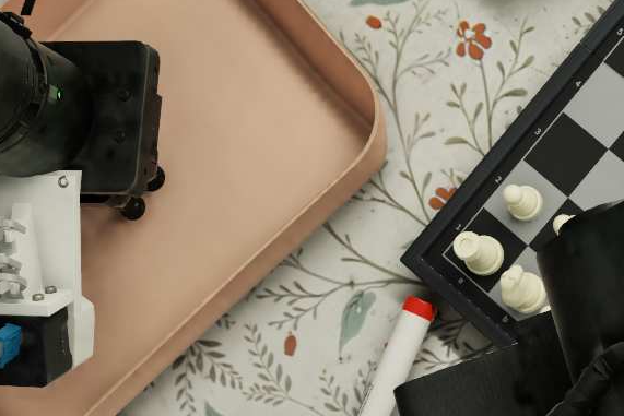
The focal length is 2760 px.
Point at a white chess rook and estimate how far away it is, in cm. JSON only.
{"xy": [481, 260], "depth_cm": 119.7}
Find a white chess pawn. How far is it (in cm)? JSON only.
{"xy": [522, 206], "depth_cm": 119.7}
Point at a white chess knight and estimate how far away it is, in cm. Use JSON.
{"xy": [530, 286], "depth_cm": 118.8}
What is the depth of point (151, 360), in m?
1.24
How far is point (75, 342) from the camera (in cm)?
118.8
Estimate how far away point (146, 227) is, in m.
1.29
